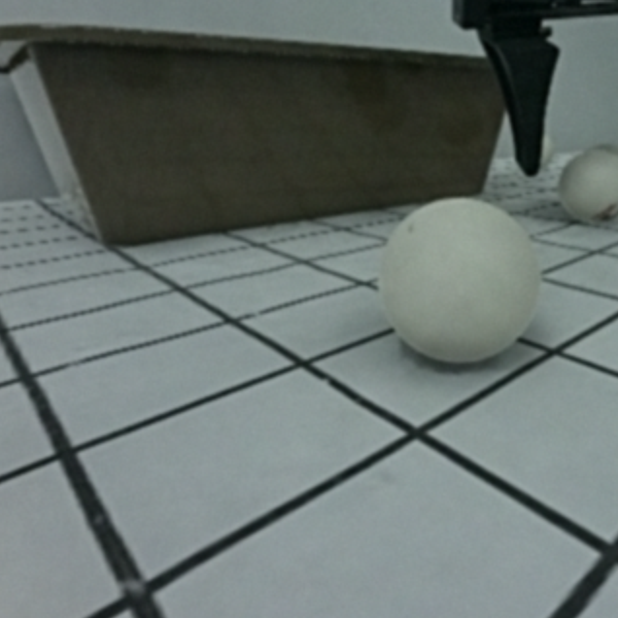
I'd like to know the distance between the brown box at (436, 119) and the spot at (197, 593). Use millimetres. Format: JSON
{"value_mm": 283}
Say the depth of the spot at (216, 166). Use millimetres. Format: JSON
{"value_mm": 259}
I'm trying to tell which is farther from the camera, the brown box at (436, 119) or the spot at (142, 535). Format: JSON
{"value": "brown box at (436, 119)"}
Distance of the spot at (0, 484) from the lens in millimetres? Format: JSON
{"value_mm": 107}
